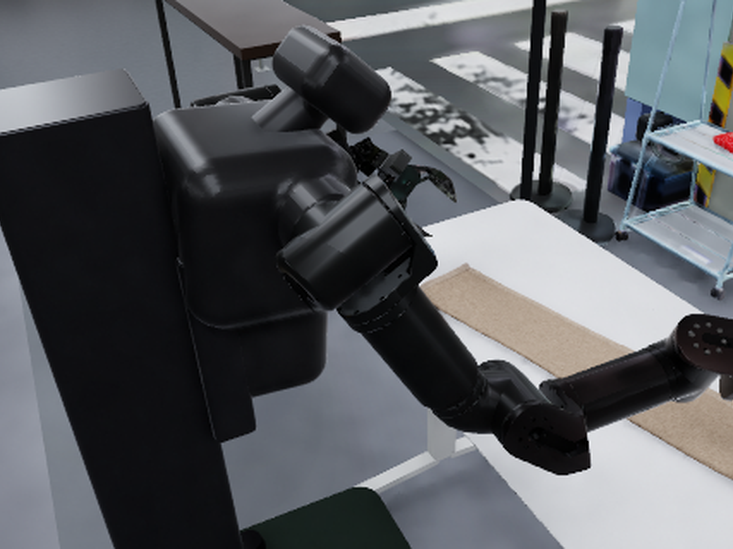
What distance separates the rack at x=697, y=234 from the camera? 10.6 ft
Judging from the image, how far is the point at x=490, y=313 from the rack at x=697, y=234? 6.6 ft
between the post at x=551, y=117 and the long brown towel at x=563, y=337 which is further from camera the post
What's the spatial distance between the post at x=551, y=117 and the point at x=417, y=421? 5.6 ft
Of the two, the point at x=351, y=102 and the point at x=45, y=129, which one is farther back? the point at x=351, y=102
I'd like to know the distance between the point at x=351, y=102 and the long brown towel at x=563, y=337. 2.6 ft
